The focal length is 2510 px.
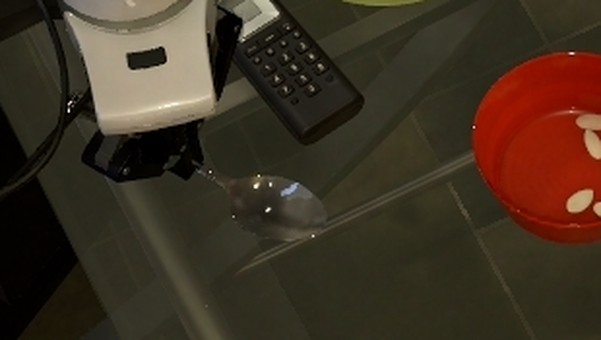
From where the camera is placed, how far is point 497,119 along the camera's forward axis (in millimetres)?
1507

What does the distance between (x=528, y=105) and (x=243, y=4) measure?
0.625 ft

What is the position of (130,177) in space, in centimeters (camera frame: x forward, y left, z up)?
(145.1, 9.8, -0.4)

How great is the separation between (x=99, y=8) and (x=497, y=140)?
30.7 cm

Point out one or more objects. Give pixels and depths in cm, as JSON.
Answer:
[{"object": "silver spoon", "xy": [258, 214], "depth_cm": 152.0}, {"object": "red bowl", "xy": [520, 109], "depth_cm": 152.0}]

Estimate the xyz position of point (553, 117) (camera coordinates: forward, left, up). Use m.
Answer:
(1.532, -0.155, 0.032)

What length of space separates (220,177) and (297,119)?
0.059 metres

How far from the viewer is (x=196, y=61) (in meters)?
1.327

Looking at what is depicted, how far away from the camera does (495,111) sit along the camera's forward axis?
150.2cm

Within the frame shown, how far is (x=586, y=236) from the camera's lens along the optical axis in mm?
1466

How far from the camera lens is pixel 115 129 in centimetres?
132.8

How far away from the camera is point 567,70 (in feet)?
4.952

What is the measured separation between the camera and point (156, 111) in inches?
52.06

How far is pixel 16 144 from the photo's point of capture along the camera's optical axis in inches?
83.37
